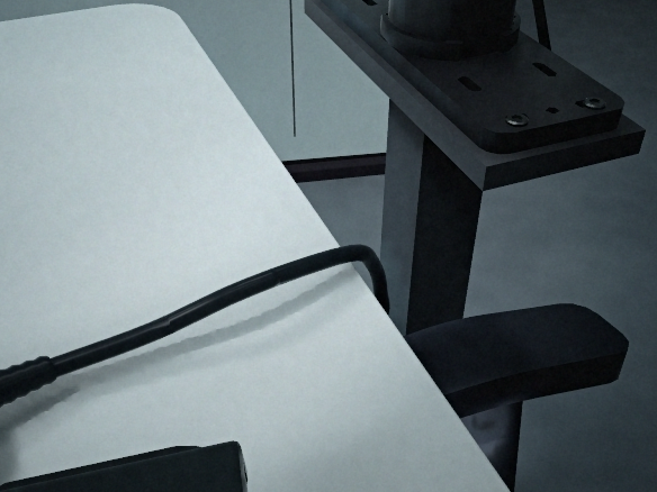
point (502, 90) vs the black glue gun cord at (158, 325) nearer: black glue gun cord at (158, 325)
point (450, 288) z-depth (centimetres): 48
distance from camera to point (469, 80) (centimetres): 35
